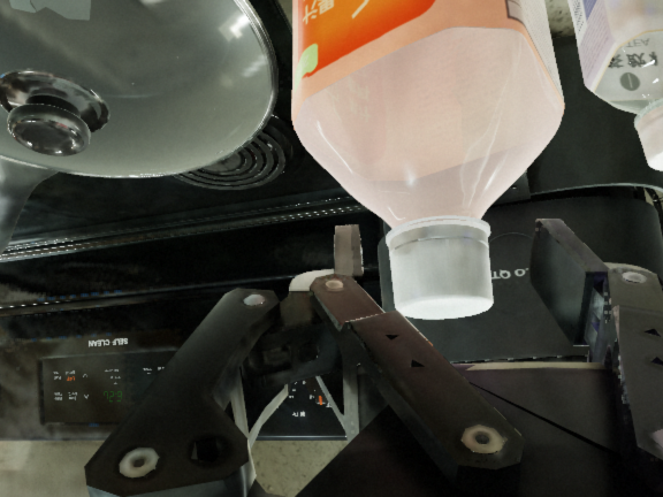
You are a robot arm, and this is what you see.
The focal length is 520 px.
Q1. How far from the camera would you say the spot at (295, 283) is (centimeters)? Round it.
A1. 13 centimeters

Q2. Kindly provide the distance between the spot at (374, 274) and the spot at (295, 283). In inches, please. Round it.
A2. 20 inches

